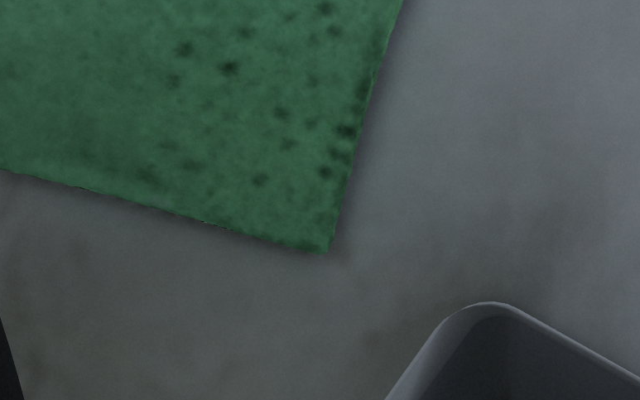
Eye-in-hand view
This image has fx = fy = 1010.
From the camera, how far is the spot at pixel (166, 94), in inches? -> 6.9 inches.
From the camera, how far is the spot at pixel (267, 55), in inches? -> 6.7 inches.
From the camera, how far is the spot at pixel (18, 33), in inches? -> 6.7 inches.
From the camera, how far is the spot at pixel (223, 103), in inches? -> 6.9 inches.
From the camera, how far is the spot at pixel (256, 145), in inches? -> 7.0 inches.
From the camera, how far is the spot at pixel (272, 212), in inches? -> 7.3 inches.
